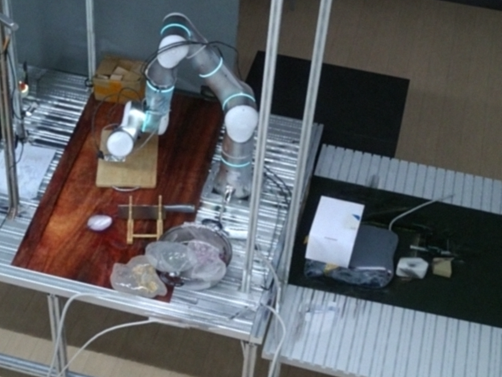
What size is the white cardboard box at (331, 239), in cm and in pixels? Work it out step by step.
Physical size ≈ 25.1 cm
Endpoints: (325, 262), (342, 200)
Apparent size = √((342 − 325)² + (262 − 200)²) = 64 px
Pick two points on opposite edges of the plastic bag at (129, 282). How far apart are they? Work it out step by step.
Physical size ≈ 16.1 cm
Endpoints: (113, 288), (156, 273)
Apparent size = √((156 − 113)² + (288 − 273)²) = 46 px
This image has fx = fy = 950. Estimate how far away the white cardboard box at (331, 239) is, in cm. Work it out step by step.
Distance from the camera = focal length × physical size ÷ apparent size = 950 × 25.1 ÷ 64 = 372.6 cm
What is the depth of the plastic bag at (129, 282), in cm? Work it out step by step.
Distance from the camera = focal length × physical size ÷ apparent size = 950 × 16.1 ÷ 46 = 332.5 cm
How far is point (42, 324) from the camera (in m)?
4.191
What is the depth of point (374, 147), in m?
4.174
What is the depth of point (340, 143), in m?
4.209
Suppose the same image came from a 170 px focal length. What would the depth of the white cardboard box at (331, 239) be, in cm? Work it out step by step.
Distance from the camera = focal length × physical size ÷ apparent size = 170 × 25.1 ÷ 64 = 66.7 cm
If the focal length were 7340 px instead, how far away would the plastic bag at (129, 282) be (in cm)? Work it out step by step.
Distance from the camera = focal length × physical size ÷ apparent size = 7340 × 16.1 ÷ 46 = 2569.0 cm
